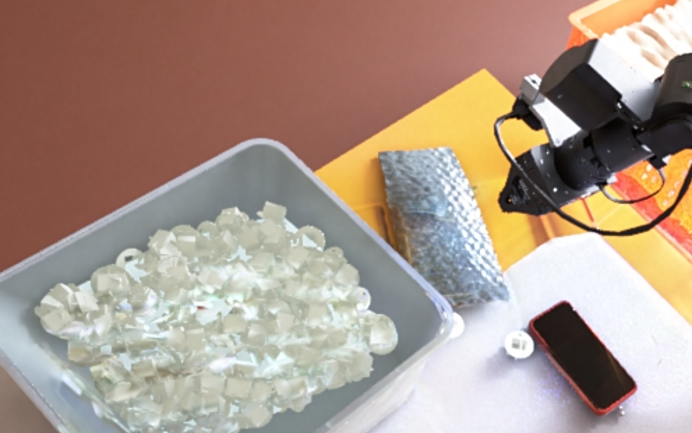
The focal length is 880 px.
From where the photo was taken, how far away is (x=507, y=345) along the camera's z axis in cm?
95.9

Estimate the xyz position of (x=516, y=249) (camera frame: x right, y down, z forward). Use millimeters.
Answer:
(208, 39, 1053)

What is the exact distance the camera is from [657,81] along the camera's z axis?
0.816m

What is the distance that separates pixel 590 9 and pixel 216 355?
1.018 metres

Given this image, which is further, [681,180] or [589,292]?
[681,180]

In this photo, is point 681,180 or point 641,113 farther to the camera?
point 681,180

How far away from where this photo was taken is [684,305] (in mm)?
1027

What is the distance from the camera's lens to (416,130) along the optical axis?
3.741 feet

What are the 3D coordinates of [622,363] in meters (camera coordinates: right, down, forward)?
(0.320, 0.170, 0.975)

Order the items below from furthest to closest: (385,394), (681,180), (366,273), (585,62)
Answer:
(681,180)
(366,273)
(385,394)
(585,62)

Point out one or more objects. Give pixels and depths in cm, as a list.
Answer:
- tub (225, 330): 87.0 cm
- black red rounded slab (568, 338): 97.0 cm
- grey plastic bag (454, 245): 101.6 cm

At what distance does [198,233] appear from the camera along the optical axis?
93.5cm

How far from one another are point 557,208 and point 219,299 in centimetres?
34.6

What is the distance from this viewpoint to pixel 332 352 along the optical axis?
852 millimetres

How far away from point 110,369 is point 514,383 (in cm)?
41.7

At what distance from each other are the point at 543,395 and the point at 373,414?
20.7 centimetres

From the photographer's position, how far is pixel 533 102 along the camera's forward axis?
35.47 inches

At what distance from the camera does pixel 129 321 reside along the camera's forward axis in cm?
87.4
